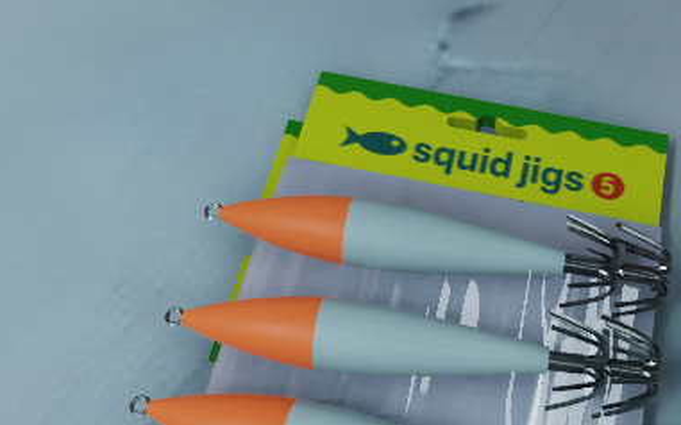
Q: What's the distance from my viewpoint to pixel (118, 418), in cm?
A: 20.2 cm
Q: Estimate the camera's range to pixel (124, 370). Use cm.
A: 20.8 cm
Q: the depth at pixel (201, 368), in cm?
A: 20.6 cm
